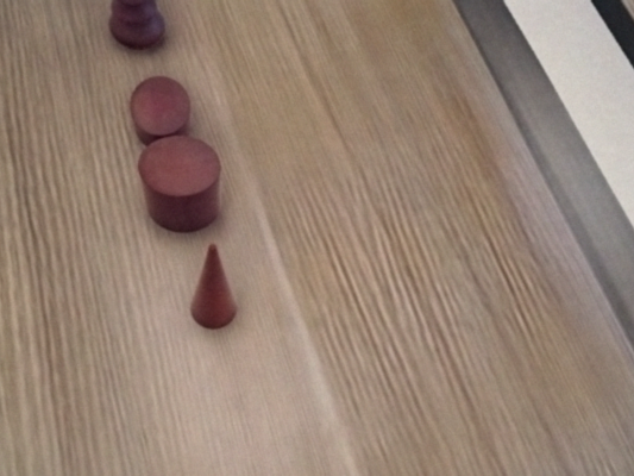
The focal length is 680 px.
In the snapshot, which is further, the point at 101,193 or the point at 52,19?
the point at 52,19

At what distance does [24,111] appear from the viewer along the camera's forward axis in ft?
1.295

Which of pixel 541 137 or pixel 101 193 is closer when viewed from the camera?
pixel 101 193

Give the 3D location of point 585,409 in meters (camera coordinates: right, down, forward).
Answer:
(0.142, 0.091, 0.356)

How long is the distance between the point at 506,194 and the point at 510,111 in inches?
2.50

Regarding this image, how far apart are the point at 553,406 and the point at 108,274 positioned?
24.4 cm

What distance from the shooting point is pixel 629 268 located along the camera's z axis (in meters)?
0.392

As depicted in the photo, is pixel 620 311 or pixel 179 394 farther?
pixel 620 311

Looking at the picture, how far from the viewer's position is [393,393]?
1.139 feet

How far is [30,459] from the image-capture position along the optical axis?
1.027 feet

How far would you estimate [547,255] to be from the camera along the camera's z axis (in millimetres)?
395

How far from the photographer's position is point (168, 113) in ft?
1.266

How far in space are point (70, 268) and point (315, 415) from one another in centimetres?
14.8

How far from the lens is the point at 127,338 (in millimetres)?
343

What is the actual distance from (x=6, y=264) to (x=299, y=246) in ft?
0.498

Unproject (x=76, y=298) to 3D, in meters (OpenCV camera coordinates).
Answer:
(-0.122, 0.031, 0.349)

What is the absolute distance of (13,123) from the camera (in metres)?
0.390
